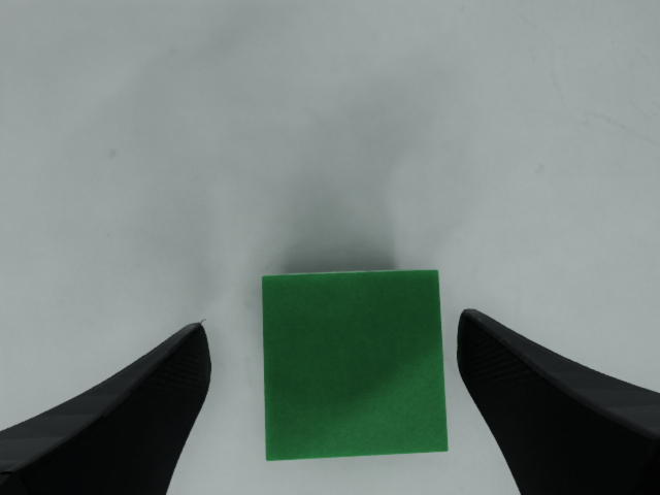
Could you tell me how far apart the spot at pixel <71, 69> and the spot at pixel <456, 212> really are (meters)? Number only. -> 0.178
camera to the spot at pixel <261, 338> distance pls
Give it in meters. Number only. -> 0.143
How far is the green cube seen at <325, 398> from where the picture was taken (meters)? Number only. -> 0.093
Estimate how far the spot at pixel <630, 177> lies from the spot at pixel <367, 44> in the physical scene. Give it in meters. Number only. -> 0.132
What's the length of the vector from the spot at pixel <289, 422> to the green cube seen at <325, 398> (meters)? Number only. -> 0.012
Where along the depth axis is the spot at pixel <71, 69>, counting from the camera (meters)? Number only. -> 0.148
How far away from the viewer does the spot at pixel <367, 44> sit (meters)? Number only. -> 0.153
